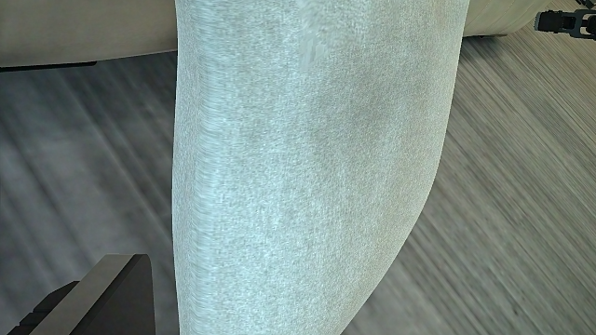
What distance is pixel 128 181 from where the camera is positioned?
47.5 centimetres

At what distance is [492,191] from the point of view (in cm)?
95.5

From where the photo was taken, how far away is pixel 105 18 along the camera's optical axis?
1.343 ft

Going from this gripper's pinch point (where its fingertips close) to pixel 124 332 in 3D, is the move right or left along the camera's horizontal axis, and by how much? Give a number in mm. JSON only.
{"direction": "left", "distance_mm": 43}

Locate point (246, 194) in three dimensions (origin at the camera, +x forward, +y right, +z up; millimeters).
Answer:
(257, -25, -13)

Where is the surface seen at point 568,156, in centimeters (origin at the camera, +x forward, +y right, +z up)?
(139.8, 71.6, 2.8)

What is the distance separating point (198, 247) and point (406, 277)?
42.1 centimetres

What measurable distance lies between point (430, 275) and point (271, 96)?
50.5 cm

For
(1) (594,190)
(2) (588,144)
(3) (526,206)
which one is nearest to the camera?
(3) (526,206)

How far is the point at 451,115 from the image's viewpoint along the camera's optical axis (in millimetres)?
1062

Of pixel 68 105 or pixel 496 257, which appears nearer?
pixel 68 105

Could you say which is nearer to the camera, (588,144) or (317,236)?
(317,236)

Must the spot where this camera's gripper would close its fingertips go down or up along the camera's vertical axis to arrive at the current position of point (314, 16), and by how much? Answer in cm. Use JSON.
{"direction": "up", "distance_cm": 8.6}

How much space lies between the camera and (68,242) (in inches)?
15.95

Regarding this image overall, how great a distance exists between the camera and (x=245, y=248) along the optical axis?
0.898 feet

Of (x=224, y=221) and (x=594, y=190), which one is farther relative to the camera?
(x=594, y=190)

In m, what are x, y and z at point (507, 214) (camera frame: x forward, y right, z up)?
(0.932, 0.369, -0.083)

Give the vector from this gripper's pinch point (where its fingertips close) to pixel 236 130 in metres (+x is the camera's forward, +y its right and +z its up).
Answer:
(0.134, -0.044, 0.040)

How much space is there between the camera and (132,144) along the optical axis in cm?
50.5

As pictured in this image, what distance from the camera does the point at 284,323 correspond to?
0.305m

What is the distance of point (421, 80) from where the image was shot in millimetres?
300

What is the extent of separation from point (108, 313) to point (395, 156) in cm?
25.7

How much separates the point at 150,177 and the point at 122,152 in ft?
0.114

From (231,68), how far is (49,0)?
21.2 centimetres

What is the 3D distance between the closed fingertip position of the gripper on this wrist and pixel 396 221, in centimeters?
26.3

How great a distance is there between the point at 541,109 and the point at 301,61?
1489 millimetres

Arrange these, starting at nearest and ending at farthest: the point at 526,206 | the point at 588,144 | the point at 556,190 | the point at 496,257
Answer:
1. the point at 496,257
2. the point at 526,206
3. the point at 556,190
4. the point at 588,144
